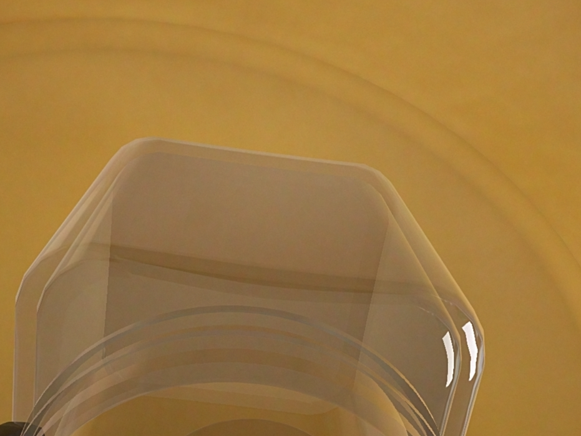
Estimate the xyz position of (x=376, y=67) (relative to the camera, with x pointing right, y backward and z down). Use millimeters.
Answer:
(21, -176, -36)

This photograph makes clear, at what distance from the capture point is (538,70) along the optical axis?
5.51 inches

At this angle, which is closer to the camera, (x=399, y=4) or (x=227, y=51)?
(x=399, y=4)

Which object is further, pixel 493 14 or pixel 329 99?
pixel 329 99

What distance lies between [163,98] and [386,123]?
0.060m

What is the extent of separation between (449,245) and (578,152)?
55 mm

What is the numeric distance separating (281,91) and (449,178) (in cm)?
5.3

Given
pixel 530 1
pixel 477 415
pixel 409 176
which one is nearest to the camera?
pixel 530 1

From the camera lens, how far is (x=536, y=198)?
0.197 metres

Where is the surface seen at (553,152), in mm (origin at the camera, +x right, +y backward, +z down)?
(61, -170, -15)

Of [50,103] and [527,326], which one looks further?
[527,326]

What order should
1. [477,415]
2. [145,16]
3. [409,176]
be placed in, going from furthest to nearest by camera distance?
[477,415], [409,176], [145,16]

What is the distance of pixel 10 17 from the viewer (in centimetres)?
17.4

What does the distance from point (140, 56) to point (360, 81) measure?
2.27 inches

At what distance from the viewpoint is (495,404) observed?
229 mm

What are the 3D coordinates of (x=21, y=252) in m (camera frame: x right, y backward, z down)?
(-0.078, -0.204, 0.010)

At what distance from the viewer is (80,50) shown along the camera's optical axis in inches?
7.32

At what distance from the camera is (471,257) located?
0.692ft

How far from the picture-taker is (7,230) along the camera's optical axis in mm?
201

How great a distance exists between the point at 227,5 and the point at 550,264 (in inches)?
4.69

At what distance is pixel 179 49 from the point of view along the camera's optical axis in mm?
186

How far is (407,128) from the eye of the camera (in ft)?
0.644

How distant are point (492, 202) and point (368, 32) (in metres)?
0.073
